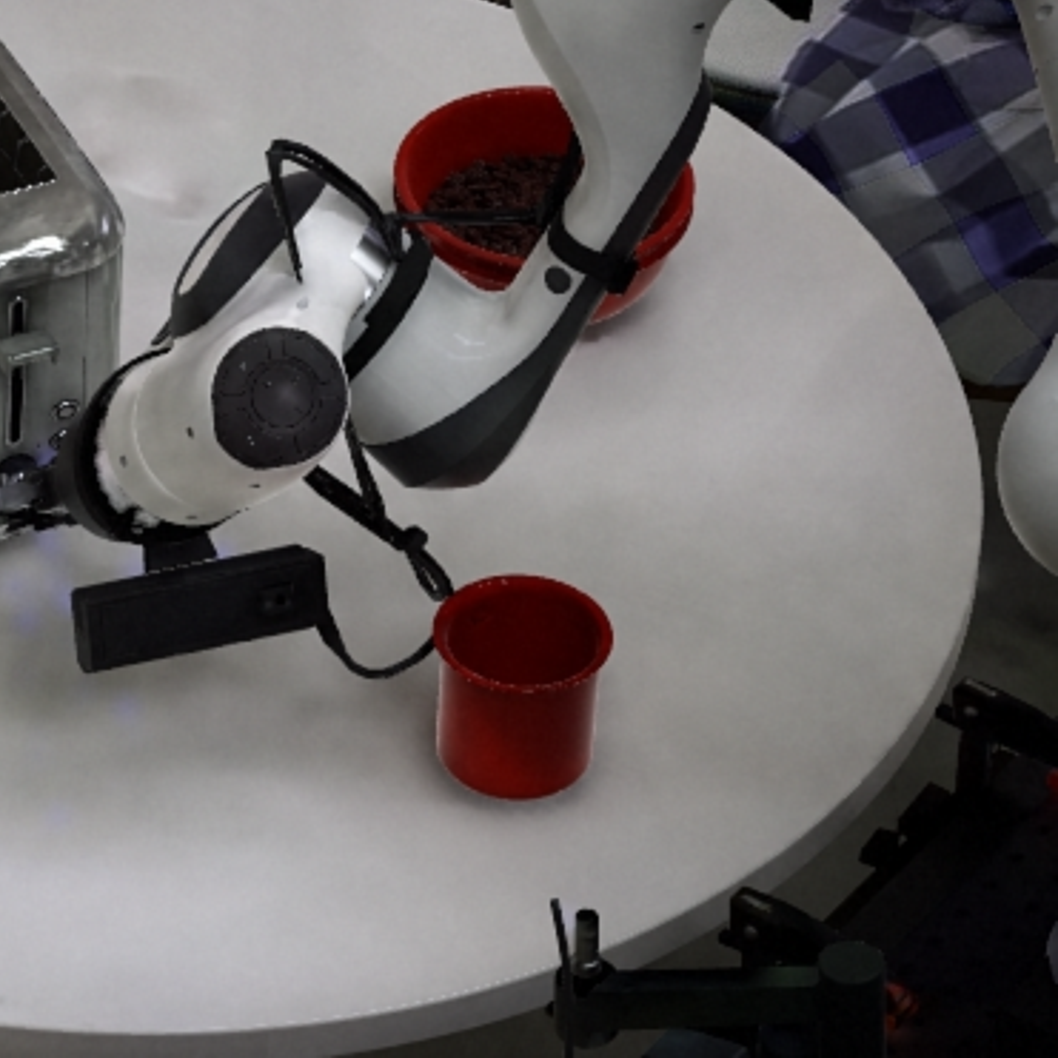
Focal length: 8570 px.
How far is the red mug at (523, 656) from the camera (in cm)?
441.7
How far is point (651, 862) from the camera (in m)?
4.354
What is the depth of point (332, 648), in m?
4.366
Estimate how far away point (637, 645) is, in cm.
448.5
